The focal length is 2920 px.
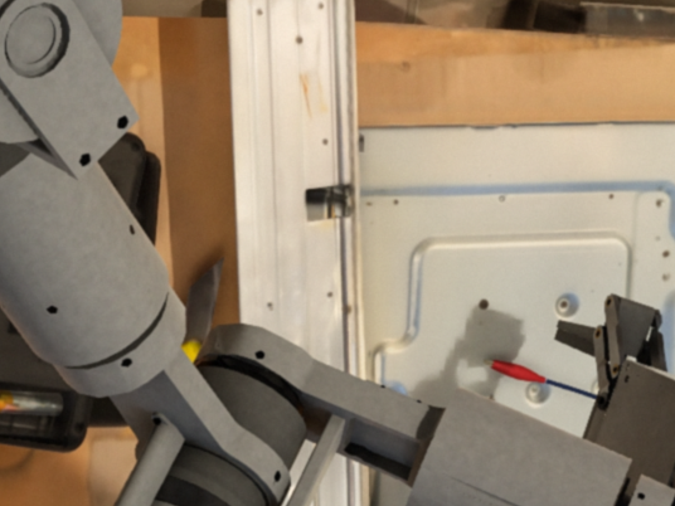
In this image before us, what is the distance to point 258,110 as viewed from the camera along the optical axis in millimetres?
1704

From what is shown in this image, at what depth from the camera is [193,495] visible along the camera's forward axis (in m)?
1.395

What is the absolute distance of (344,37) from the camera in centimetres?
172.4

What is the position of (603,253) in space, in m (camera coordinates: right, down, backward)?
(0.166, 0.000, -1.821)

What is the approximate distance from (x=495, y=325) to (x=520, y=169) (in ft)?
0.321

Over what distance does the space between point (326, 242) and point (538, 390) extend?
18.1 centimetres

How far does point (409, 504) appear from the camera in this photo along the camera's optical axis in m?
1.436

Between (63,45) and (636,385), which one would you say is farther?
(636,385)

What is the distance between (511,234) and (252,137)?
7.53 inches

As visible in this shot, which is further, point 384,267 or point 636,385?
point 384,267

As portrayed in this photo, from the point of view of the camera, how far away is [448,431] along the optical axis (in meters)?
1.426

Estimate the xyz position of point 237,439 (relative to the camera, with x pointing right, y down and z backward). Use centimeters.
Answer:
(-4.8, 9.0, -140.9)

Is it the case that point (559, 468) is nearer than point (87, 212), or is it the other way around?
point (87, 212)

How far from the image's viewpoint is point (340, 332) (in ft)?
5.769

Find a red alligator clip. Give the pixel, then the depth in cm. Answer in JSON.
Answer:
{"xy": [504, 368], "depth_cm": 180.4}

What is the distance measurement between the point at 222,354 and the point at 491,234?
15.18 inches

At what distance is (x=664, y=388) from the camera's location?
62.73 inches

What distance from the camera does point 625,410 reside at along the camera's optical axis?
5.332ft

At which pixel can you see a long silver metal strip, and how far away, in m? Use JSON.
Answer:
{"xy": [283, 32], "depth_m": 1.705}
